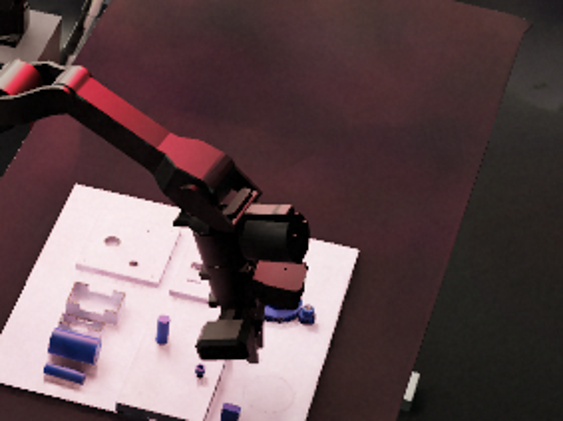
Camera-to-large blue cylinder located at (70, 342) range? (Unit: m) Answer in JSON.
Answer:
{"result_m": 2.52}
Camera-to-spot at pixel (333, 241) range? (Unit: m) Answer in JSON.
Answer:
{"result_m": 2.77}
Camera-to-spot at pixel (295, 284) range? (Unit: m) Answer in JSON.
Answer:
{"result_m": 2.41}
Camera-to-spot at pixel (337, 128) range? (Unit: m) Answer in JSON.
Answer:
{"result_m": 2.96}
